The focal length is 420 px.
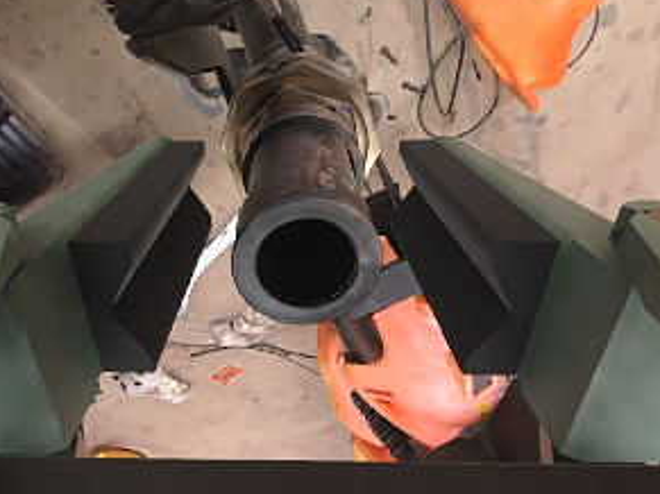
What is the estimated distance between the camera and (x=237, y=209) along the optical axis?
29.88 inches

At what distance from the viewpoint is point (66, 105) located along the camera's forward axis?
0.562 metres

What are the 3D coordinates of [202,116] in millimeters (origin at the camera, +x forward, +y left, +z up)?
(638, 206, 207)

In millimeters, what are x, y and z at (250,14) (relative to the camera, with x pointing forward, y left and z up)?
(267, 54, 153)

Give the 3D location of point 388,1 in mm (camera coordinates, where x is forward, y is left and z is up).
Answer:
(632, -81, 367)

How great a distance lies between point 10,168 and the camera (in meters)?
0.507

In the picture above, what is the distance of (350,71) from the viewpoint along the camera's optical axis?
360mm

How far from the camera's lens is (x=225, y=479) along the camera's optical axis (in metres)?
0.022

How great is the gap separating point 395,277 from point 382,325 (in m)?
0.397

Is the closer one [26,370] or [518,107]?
[26,370]

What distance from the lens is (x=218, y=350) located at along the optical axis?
0.945m

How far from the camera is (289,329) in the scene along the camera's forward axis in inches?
39.50

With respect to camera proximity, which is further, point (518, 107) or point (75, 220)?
point (518, 107)

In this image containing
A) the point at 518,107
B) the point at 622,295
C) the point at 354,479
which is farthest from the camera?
the point at 518,107

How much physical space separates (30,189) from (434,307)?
0.645 m

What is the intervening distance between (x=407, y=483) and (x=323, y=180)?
0.155 ft

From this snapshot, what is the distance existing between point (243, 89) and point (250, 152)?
29mm

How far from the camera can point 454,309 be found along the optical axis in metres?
0.068

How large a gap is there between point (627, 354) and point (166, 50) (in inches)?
3.40

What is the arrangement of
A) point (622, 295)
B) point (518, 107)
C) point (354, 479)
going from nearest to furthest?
point (354, 479) < point (622, 295) < point (518, 107)

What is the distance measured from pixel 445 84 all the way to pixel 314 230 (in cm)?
74.0

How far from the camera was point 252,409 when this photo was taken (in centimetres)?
115.6
